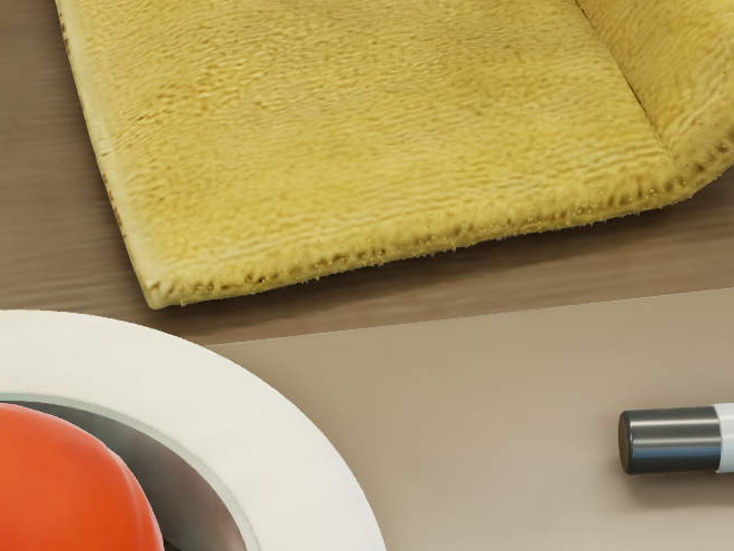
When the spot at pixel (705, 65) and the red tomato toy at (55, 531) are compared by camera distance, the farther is the spot at pixel (705, 65).
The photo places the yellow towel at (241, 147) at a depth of 54.2 cm.
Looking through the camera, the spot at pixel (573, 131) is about 54.4 cm away.
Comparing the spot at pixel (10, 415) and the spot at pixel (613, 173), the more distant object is the spot at pixel (613, 173).
